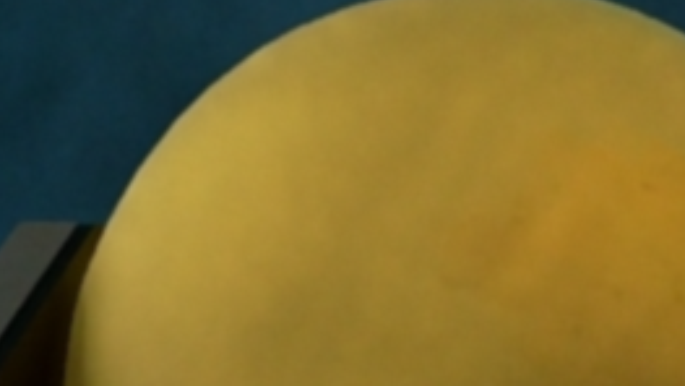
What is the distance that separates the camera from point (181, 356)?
0.112 m

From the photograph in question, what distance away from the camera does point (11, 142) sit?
0.817 feet

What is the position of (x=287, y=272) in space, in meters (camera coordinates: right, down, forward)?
(-0.004, 0.005, 0.113)

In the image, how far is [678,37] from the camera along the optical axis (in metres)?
0.138

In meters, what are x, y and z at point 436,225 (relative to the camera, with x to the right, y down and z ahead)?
(0.006, 0.002, 0.114)

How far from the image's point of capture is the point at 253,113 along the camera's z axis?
0.128 m

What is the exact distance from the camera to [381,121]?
12.1 centimetres

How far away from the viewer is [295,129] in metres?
0.124

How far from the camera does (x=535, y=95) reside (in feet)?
0.401

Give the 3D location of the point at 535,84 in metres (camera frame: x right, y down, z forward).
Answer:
(0.014, -0.008, 0.123)

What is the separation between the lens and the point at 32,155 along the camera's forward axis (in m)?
0.249

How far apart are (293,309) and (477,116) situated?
2.1 centimetres

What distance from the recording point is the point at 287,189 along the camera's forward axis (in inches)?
4.69
